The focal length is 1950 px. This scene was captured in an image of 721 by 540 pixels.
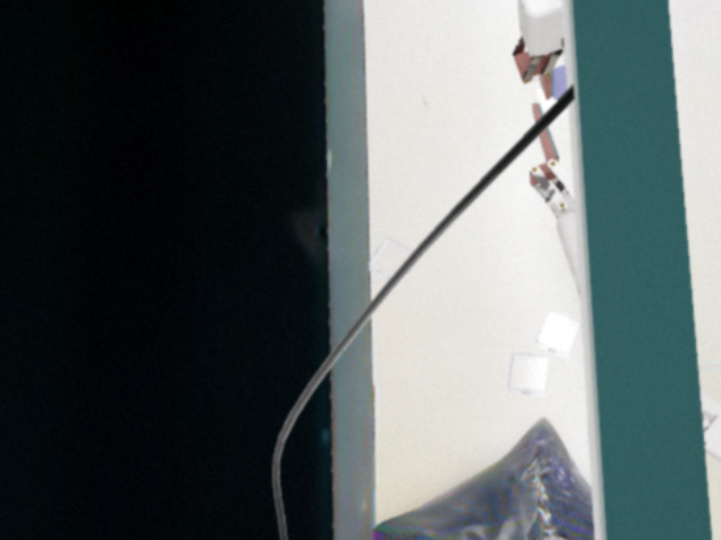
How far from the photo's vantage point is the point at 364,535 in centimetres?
189.2

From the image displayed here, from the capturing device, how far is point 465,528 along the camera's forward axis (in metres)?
1.809

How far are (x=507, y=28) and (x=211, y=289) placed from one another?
0.416 m

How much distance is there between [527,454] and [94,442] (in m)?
0.435

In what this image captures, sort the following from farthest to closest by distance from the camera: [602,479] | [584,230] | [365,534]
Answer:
[365,534] → [584,230] → [602,479]

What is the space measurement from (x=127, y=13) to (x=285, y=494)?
56.2 cm

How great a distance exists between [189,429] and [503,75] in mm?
492

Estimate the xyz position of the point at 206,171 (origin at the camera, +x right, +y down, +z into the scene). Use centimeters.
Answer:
(-16.1, -10.2, 204.0)

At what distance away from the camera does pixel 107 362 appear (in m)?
1.980

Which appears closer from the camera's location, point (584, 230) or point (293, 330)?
point (584, 230)

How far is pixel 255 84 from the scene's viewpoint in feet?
6.785

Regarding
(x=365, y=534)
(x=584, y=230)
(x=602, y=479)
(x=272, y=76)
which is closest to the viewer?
(x=602, y=479)

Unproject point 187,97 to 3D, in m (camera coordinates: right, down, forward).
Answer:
(-0.183, -0.183, 2.070)

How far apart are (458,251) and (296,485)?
288mm

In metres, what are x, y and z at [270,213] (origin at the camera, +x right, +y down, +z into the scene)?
(-0.093, -0.058, 2.018)

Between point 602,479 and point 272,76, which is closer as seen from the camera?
point 602,479

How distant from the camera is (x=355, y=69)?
2.055 meters

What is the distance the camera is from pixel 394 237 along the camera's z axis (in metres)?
1.990

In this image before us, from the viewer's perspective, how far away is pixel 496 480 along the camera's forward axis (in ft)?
6.084

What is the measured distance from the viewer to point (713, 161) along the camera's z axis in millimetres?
1987

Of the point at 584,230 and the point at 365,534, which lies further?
the point at 365,534

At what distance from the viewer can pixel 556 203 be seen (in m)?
1.847

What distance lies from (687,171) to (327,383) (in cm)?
42.4
